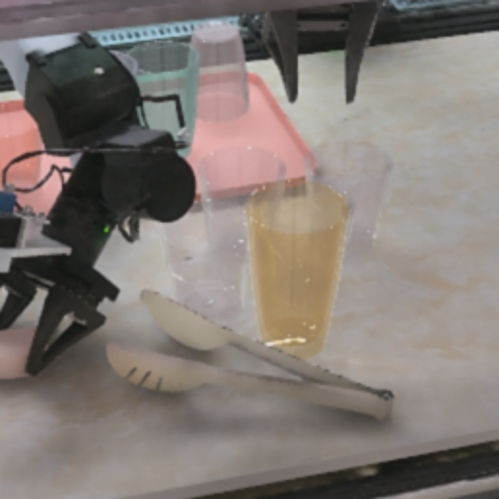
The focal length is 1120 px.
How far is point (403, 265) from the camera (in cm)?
107.6
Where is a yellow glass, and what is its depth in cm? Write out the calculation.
Position in the image: (293, 215)
Edge pixels: (249, 261), (340, 274)
Size in pixels = √((340 − 249)² + (274 − 261)²) = 92 px
Actual size ≈ 7.5 cm
Distance from the camera = focal length × actual size / size in pixels = 1120 × 7.5 / 92 = 91.3 cm
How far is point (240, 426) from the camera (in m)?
0.904
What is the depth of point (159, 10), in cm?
58.3
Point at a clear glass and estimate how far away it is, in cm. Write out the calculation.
Position in the image: (368, 186)
Edge pixels: (335, 141), (377, 226)
Size in pixels = √((377 − 335)² + (226 − 141)²) = 95 px
Actual size ≈ 9.4 cm
Distance from the camera = focal length × actual size / size in pixels = 1120 × 9.4 / 95 = 110.8 cm
